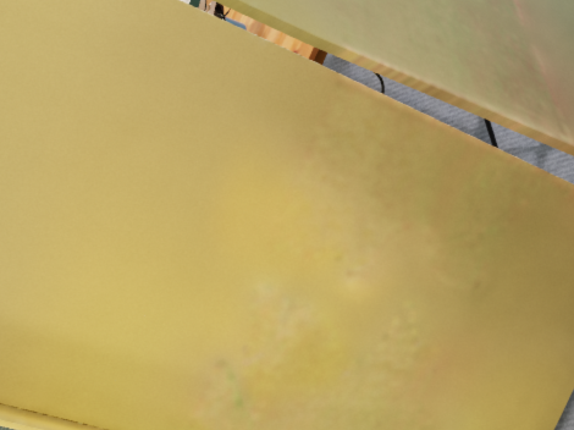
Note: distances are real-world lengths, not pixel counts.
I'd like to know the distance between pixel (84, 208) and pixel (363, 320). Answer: 0.83 m
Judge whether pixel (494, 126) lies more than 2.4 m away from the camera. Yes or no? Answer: yes
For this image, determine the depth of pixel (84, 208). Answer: 3.46 m
